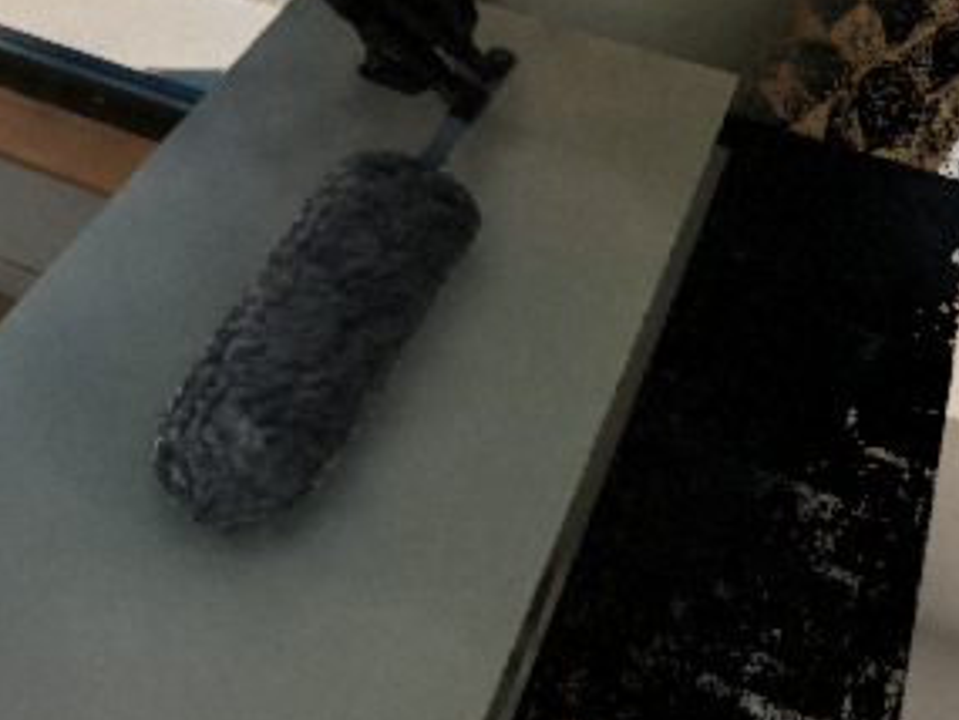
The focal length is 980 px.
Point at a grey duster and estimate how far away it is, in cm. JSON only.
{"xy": [284, 408], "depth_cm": 55.0}
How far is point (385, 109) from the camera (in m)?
0.805
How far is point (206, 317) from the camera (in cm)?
67.3
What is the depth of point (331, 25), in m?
0.871
